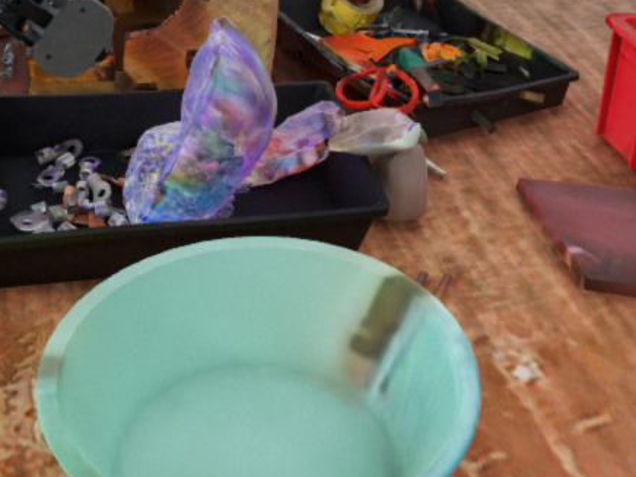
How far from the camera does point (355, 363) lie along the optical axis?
0.727m

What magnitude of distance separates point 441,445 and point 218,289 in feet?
0.702

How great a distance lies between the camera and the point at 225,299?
732 mm

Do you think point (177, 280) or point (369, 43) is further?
point (369, 43)

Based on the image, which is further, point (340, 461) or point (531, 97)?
point (531, 97)

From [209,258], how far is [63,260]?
15.4cm

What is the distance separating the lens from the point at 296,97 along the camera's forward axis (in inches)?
40.49

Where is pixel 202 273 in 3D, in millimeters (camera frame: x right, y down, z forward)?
(-85, 26, 721)

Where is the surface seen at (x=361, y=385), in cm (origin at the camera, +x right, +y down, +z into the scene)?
(3.1, 10.8, 72.5)

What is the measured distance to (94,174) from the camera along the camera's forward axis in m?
0.931

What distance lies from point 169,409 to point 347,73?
510 millimetres

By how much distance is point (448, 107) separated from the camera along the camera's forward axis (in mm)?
1040

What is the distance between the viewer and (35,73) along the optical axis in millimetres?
990

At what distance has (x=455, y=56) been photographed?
1.150 meters

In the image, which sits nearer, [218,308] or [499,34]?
[218,308]

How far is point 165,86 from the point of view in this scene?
3.396 ft

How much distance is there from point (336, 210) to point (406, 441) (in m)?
0.230

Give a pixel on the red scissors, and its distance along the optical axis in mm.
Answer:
[343, 82], 1023 mm
